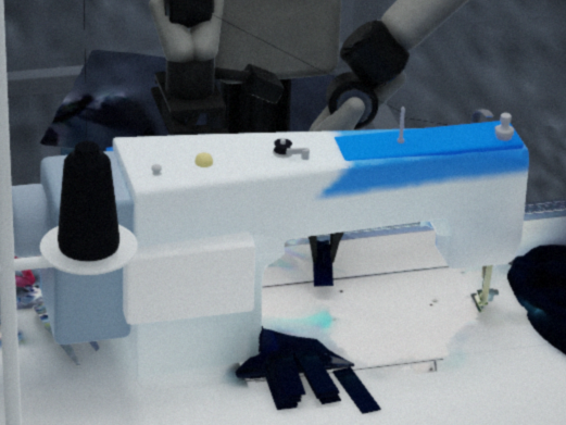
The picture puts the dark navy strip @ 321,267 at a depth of 2.61 m.
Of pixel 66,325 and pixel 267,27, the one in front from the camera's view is pixel 66,325.
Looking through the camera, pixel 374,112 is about 2.55 m away.
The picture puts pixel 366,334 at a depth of 2.55 m.
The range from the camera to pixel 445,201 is 2.46 m.
